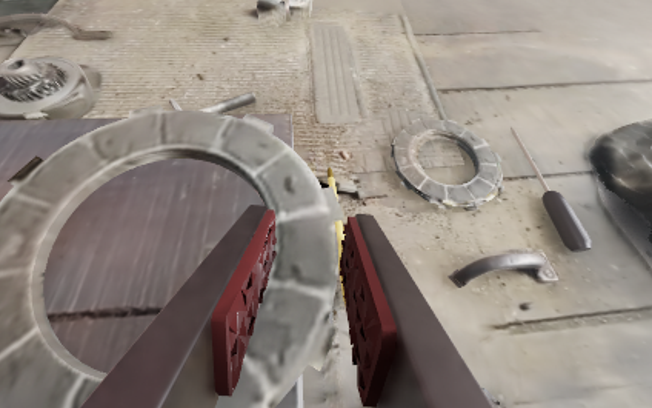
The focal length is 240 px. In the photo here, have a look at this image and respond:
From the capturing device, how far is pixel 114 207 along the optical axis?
0.373 ft

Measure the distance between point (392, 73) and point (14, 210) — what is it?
1.214 ft

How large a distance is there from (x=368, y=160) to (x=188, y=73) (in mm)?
260

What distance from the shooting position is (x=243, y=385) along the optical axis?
0.058 meters

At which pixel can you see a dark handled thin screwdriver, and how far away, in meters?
(572, 239), 0.220 meters

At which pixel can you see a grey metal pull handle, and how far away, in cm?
(483, 267), 19.4 cm

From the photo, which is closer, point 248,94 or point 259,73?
point 248,94

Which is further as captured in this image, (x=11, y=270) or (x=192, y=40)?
(x=192, y=40)

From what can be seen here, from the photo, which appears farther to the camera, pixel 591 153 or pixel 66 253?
pixel 591 153

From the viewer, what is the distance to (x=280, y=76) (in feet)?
1.040

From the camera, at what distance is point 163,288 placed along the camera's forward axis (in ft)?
0.321

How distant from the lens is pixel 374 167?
255 millimetres

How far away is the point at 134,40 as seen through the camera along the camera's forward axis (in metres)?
0.333

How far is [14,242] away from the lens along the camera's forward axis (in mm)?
66

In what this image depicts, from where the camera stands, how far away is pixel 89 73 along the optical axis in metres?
0.294

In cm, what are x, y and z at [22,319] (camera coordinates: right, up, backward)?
(-8.2, -3.1, -5.9)

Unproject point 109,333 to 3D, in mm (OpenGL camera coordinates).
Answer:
(-85, -51, -88)
